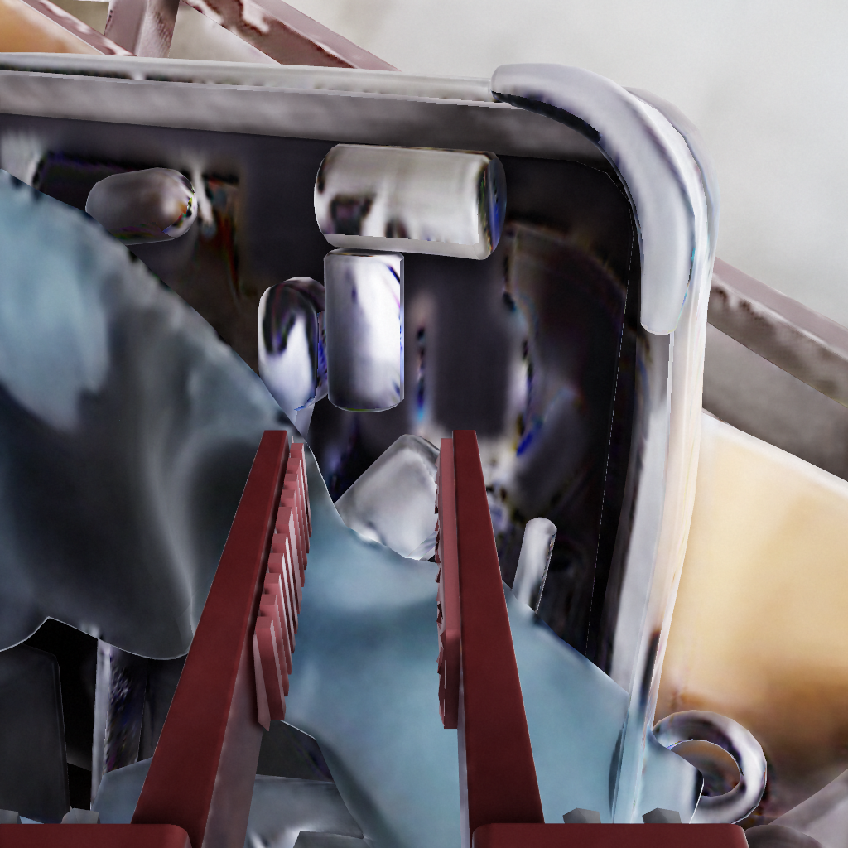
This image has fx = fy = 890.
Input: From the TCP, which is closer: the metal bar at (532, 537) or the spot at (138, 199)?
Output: The metal bar at (532, 537).
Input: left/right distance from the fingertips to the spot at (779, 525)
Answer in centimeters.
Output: 9.0 cm to the right.
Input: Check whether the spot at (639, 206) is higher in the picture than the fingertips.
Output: Yes.
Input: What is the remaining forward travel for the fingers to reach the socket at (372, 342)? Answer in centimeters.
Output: 4.8 cm.
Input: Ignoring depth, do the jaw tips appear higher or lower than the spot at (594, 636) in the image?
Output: Higher.
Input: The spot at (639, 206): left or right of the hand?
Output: Right.
